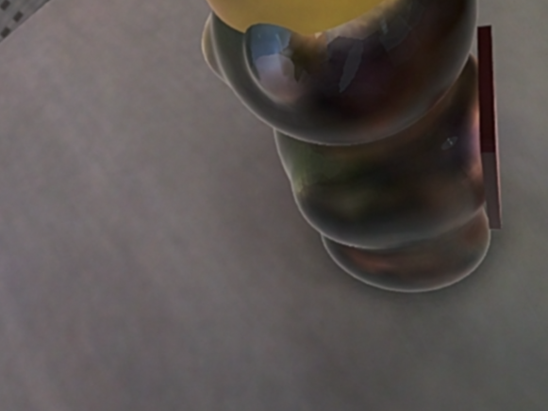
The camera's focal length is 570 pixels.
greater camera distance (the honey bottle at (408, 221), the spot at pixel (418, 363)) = the spot at pixel (418, 363)
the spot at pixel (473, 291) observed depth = 180 mm
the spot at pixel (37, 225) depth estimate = 257 mm
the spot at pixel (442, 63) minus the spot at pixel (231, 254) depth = -121 mm
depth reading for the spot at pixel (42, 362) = 227 mm
